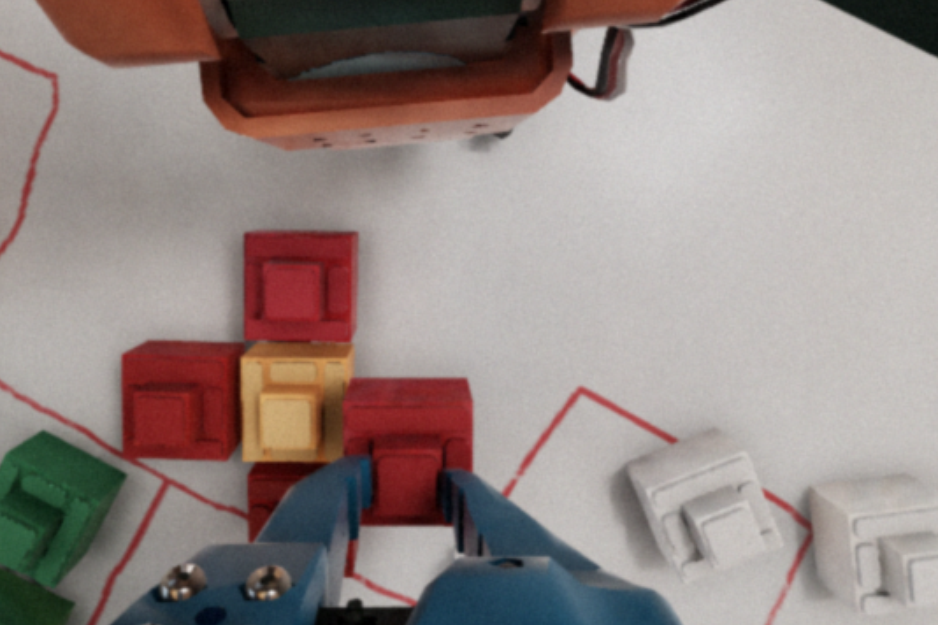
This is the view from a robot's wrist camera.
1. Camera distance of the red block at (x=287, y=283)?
6.9 in
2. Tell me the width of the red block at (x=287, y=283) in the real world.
1.3 in
